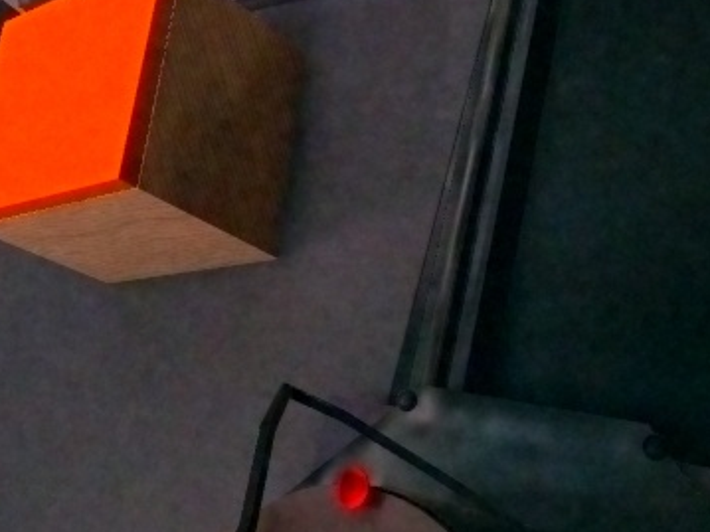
Looking through the camera, point (430, 499) is about 11.2 inches away.
Measured from the camera, the closer of point (105, 289) and point (236, 445) is point (236, 445).
Measured from the camera, point (523, 364) is 14.8 inches away.
